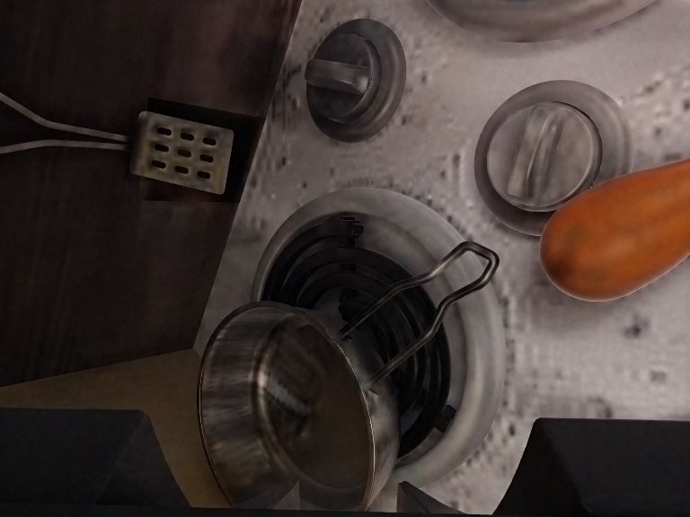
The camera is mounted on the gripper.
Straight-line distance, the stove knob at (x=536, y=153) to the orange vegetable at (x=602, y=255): 40 millimeters.
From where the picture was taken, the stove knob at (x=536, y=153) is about 166 millimeters away.
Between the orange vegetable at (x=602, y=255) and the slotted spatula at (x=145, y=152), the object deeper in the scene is the slotted spatula.
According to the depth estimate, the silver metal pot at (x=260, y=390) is 252 millimeters from the camera.
